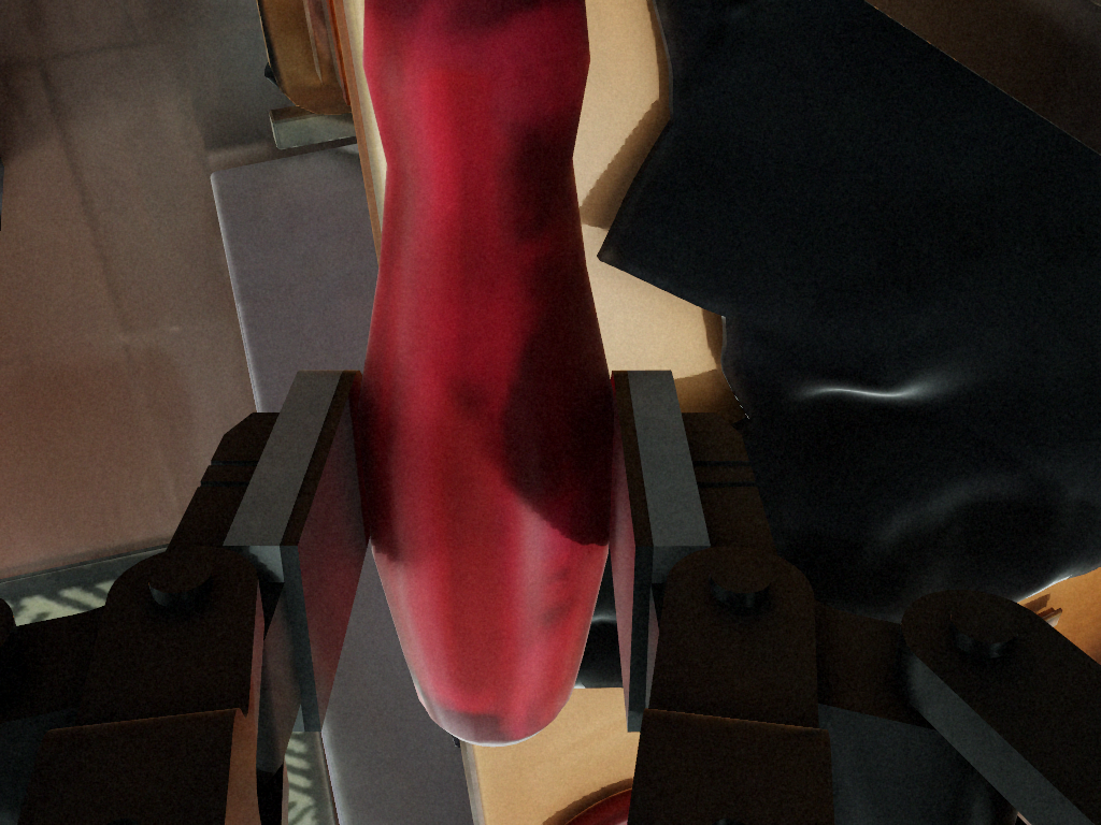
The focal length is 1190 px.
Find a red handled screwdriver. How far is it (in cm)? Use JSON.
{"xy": [477, 639], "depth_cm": 13.7}
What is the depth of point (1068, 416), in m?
0.272
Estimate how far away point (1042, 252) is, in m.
0.265
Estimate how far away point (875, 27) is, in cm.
23.2
